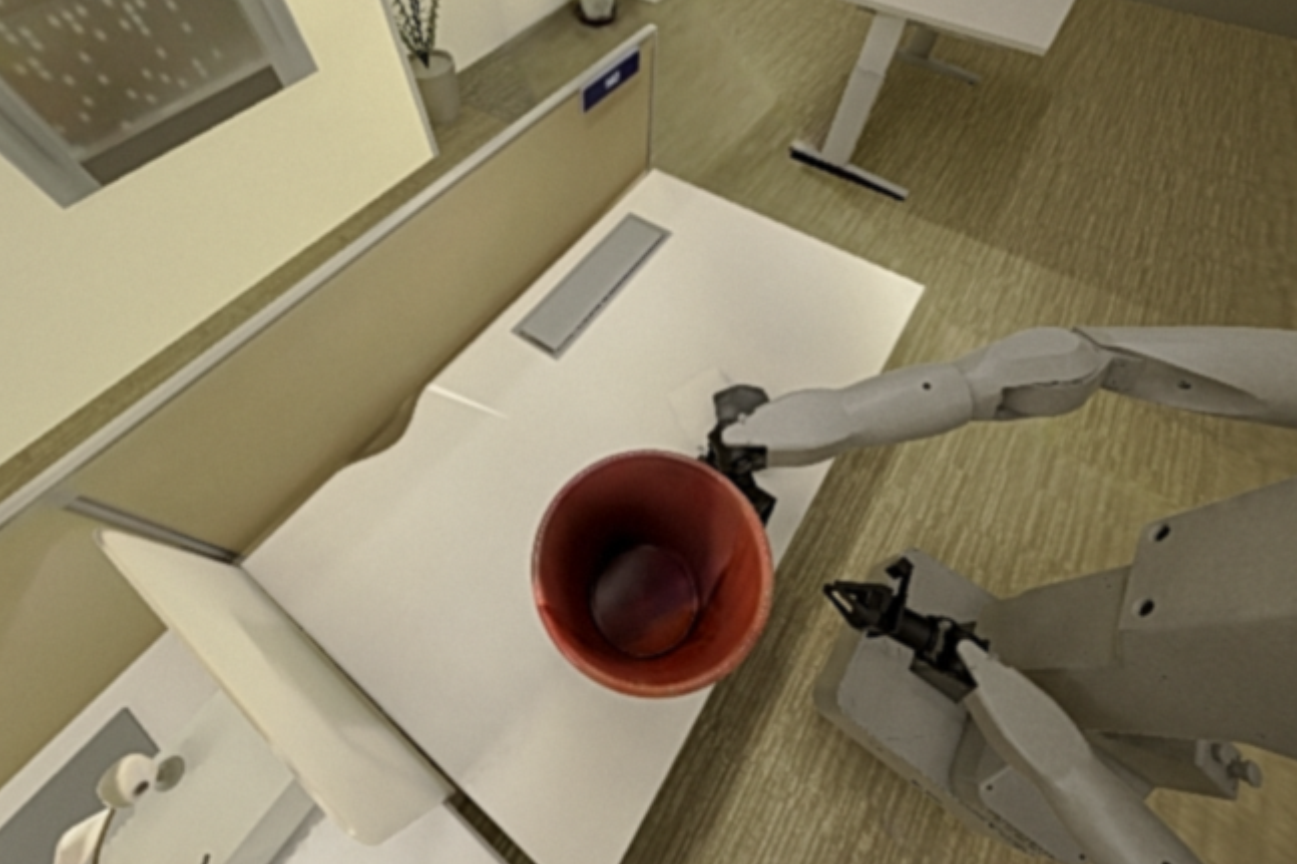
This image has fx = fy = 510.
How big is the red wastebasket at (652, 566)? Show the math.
Actual size ≈ 30.3 cm
Edge pixels: (652, 449), (652, 699)
Size in the image = 699 − 449 = 250 px
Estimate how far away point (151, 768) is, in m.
0.599
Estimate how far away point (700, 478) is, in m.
0.719
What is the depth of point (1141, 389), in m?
0.666
